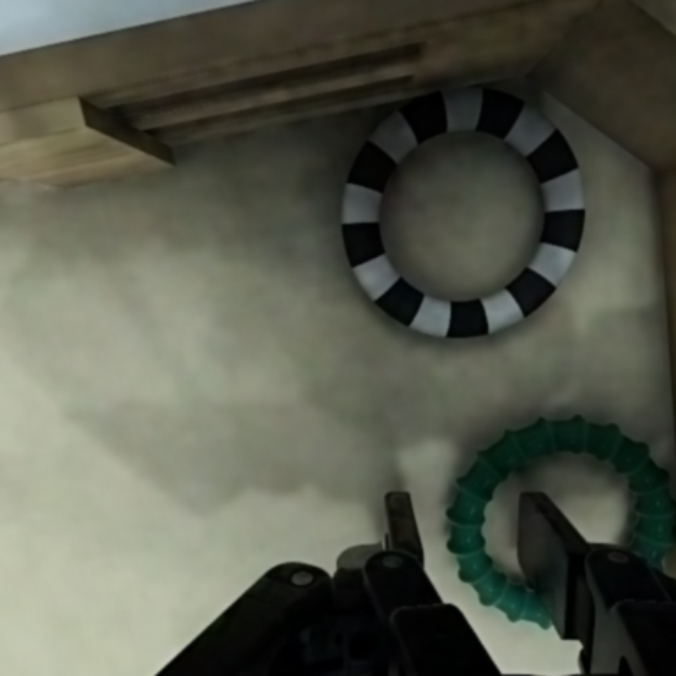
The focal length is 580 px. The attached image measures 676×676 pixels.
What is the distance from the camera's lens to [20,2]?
0.495ft

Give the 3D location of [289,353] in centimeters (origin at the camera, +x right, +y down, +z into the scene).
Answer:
(-1.3, 0.5, 16.0)

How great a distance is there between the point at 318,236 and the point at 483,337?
0.170 ft

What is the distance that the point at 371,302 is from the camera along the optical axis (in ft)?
0.515

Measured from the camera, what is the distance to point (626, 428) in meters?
0.160

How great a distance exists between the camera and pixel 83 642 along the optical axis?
0.575 feet

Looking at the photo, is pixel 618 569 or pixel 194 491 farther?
pixel 194 491

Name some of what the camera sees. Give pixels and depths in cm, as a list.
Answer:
- dark green ring [512, 457]: 15.2 cm

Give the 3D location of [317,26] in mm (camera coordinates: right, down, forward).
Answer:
(-3, -51, 99)

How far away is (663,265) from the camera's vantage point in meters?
0.152

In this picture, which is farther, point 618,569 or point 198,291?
point 198,291

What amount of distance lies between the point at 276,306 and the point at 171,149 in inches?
1.87

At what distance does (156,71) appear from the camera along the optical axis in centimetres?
10.1

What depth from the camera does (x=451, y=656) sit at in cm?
8.0

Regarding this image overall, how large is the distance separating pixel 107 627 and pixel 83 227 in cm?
12.0

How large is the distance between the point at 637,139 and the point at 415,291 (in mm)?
63

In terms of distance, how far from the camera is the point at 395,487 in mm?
165

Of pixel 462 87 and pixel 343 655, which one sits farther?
pixel 462 87
